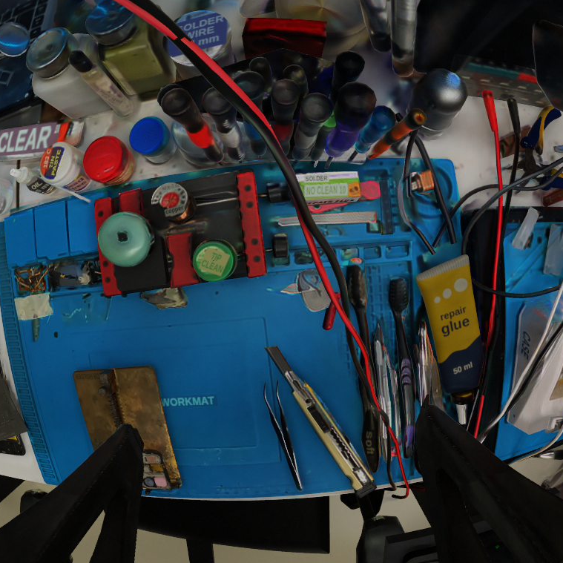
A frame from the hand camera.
Question: What's the length of the vector from the mint green round disc at 127,250 to the beige utility knife at 323,424?
Answer: 20.5 centimetres

Question: Q: distance between point 298,8 and point 187,416?
Answer: 36.6 centimetres

Question: How far is the mint green round disc at 127,250 from where the picture was taken?
Answer: 24.4 centimetres

Question: Camera distance of the beige utility knife at 323,424?
Answer: 27.1 centimetres

